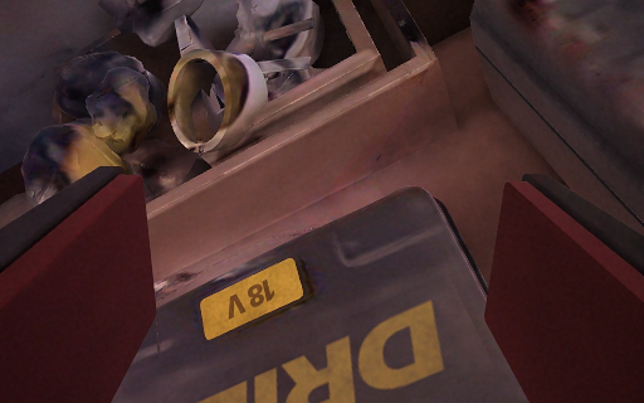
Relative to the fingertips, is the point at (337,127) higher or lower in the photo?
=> Higher
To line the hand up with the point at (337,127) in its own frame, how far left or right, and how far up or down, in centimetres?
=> right by 1.8, down by 6.4
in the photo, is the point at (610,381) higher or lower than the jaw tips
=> Lower
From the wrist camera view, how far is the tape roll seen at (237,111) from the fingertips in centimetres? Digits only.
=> 38.1
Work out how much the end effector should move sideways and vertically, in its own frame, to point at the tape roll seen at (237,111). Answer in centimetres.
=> left by 6.9, down by 4.7
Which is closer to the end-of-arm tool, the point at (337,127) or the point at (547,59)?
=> point at (547,59)
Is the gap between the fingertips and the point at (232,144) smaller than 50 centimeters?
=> Yes
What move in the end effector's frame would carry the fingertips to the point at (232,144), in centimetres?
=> left by 7.8, down by 8.0, forward by 38.7
